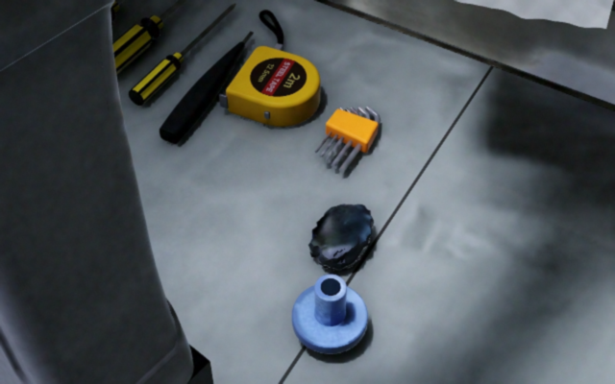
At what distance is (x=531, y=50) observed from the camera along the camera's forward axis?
0.628 metres

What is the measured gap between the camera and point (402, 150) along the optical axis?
0.595 meters

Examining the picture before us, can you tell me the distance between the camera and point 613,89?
2.013 feet

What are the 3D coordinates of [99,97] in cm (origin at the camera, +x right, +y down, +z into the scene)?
(-5.1, -2.3, 21.1)

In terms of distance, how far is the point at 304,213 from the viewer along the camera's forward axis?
22.03 inches

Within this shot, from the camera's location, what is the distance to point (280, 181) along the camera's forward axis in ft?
1.892

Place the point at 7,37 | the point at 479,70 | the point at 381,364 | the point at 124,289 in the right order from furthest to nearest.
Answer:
the point at 479,70 → the point at 381,364 → the point at 124,289 → the point at 7,37

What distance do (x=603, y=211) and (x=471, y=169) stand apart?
0.090 m

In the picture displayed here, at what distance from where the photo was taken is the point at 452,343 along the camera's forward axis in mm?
498

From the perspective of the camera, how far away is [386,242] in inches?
21.44

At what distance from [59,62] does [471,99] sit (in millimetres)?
471

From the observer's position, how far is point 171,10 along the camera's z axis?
2.212 feet

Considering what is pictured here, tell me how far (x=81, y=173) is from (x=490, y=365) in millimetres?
330

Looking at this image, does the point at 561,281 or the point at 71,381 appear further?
the point at 561,281

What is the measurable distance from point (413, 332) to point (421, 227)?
79mm

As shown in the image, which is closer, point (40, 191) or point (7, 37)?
point (7, 37)

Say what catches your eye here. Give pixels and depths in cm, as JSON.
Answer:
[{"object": "small yellow screwdriver", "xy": [154, 79], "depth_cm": 62.1}, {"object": "blue flanged disc", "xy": [334, 325], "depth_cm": 48.4}, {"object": "yellow tape measure", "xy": [267, 76], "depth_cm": 60.8}]

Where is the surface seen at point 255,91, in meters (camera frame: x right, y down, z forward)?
(-0.037, -0.070, 0.598)
